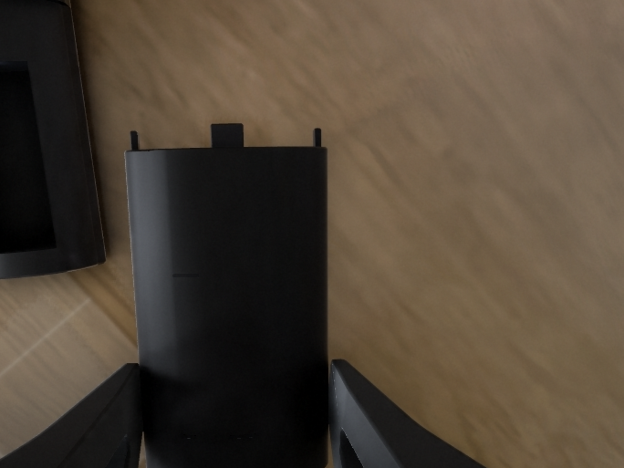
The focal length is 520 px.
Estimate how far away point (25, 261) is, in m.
0.137
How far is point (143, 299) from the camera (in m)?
0.102
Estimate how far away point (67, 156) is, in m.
0.138
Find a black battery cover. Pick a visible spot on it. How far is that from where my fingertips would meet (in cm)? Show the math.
Where the fingertips would meet: pixel (236, 383), depth ≈ 11.3 cm
Black battery cover: pixel (224, 213), depth ≈ 9.5 cm
Forward = object depth - fingertip depth = 9.5 - 11.3 = -1.8 cm
Right of the fingertips ≈ -0.1 cm
Down from the fingertips ≈ -3.6 cm
Total distance = √(forward² + right² + down²) = √((-1.8)² + (-0.1)² + (-3.6)²) = 4.0 cm
